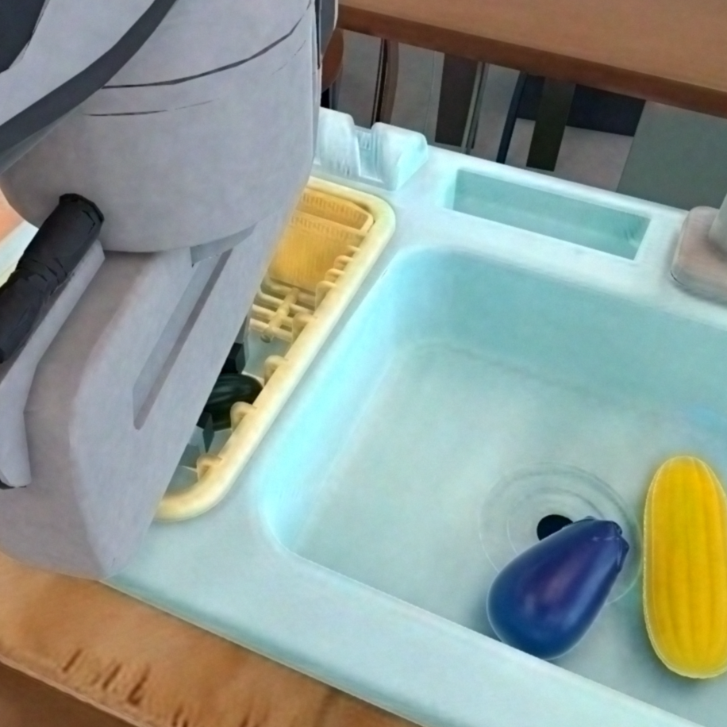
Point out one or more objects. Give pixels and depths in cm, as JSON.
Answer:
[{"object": "purple eggplant", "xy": [527, 593], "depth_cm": 27.5}, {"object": "yellow dish rack", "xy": [318, 247], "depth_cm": 36.2}, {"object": "yellow corn", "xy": [690, 540], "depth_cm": 29.3}, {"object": "grey faucet", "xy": [690, 250], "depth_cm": 34.6}]

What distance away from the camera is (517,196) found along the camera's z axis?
39.1 centimetres

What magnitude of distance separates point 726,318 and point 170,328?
0.228 meters

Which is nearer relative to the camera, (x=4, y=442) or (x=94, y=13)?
(x=94, y=13)

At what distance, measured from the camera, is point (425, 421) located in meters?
0.365

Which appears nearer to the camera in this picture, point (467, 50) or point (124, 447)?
point (124, 447)

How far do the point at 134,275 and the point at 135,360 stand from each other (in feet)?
0.069

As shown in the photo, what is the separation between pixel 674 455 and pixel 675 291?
7.3 cm

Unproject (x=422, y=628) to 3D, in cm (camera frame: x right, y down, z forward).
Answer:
(1.8, 7.9, 24.2)

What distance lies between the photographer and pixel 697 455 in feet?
1.173

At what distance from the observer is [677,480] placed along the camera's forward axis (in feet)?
1.028

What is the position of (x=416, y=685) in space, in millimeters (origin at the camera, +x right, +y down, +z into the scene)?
(15, 92, 231)

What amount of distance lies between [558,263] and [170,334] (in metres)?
0.188

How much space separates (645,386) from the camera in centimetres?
36.2

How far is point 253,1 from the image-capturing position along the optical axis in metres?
0.173

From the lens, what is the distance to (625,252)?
15.32 inches

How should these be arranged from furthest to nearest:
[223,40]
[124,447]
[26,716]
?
[26,716], [124,447], [223,40]

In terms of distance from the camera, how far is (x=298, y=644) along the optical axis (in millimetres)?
238
